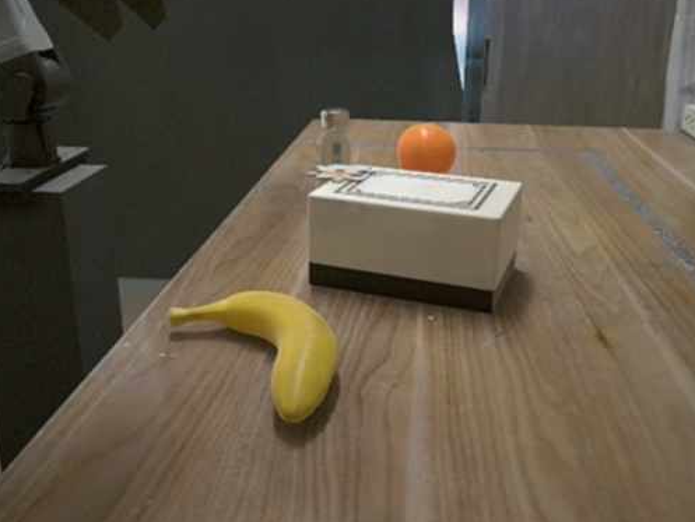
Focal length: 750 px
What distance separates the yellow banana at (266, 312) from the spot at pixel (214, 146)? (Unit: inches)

88.1 in

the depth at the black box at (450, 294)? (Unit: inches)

23.7 in

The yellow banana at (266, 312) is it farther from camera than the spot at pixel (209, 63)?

no

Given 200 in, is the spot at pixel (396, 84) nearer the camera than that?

yes

